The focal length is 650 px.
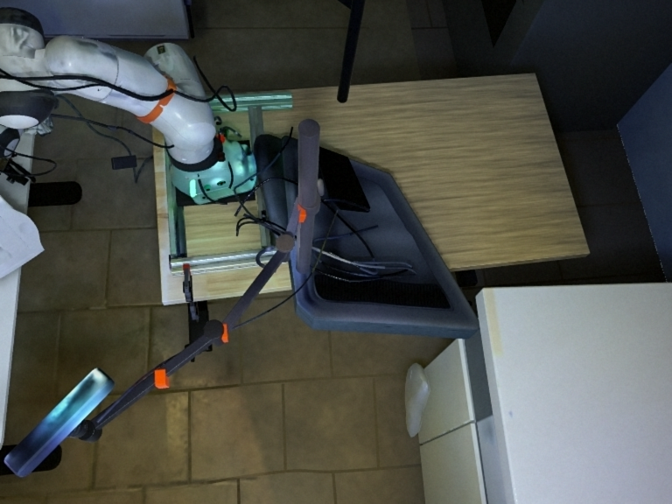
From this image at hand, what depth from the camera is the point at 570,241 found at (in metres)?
1.82

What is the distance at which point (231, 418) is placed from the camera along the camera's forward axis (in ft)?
7.48

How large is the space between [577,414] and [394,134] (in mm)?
914

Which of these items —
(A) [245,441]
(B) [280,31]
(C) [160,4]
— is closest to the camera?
(A) [245,441]

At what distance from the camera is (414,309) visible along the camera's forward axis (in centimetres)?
159.2

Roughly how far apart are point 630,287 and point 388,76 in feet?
5.48

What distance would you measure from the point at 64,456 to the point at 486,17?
2211mm

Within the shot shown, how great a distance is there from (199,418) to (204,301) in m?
0.42

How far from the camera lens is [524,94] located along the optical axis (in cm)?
198.8

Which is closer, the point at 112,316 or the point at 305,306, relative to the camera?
the point at 305,306

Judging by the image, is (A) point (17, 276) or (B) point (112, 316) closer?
(A) point (17, 276)

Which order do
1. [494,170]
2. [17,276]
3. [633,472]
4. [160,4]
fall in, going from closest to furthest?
[633,472], [17,276], [494,170], [160,4]

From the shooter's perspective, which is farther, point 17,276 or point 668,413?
point 17,276

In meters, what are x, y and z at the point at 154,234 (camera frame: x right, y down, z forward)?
(-0.697, -0.065, 2.508)

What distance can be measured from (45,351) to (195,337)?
0.57m

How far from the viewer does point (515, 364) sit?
1436 mm

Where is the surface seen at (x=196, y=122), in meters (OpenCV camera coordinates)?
(-0.285, -0.264, 1.336)

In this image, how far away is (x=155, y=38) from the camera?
282.3 centimetres

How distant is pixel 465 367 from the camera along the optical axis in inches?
68.25

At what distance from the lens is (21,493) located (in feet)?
6.99

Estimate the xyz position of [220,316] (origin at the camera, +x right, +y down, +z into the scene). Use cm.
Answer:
(-42.8, 23.7, 241.3)

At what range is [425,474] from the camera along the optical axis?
2.16 m

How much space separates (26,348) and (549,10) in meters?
2.11
